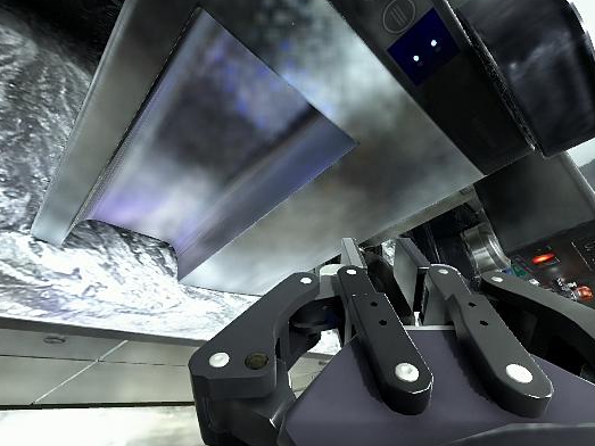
Operator: From this vantage point, how far off is the cupboard at (6, 387)? Answer in a sentence.
Robot: Looking through the camera, the cupboard at (6, 387) is about 63.1 cm away.
Operator: From this vantage point, how far off is pixel (73, 287)? Answer in a sentence.
Robot: Looking through the camera, pixel (73, 287) is about 35.7 cm away.
Operator: From this vantage point, how far off is pixel (157, 331)? Answer in a sentence.
Robot: Looking through the camera, pixel (157, 331) is about 39.3 cm away.
Operator: From this vantage point, how far off is pixel (396, 399)? Answer in a sentence.
Robot: Looking through the camera, pixel (396, 399) is about 6.7 cm away.
Operator: From this vantage point, how far off is pixel (44, 383)? Answer in a sentence.
Robot: Looking through the camera, pixel (44, 383) is about 63.2 cm away.
Operator: From this vantage point, how far off is pixel (237, 430)? Answer in a sentence.
Robot: Looking through the camera, pixel (237, 430) is about 8.1 cm away.
Operator: dist pixel (157, 331) to the cupboard at (6, 387)? Answer in a sentence.
Robot: Measured point to point, pixel (157, 331) and the cupboard at (6, 387) are 50.3 cm apart.
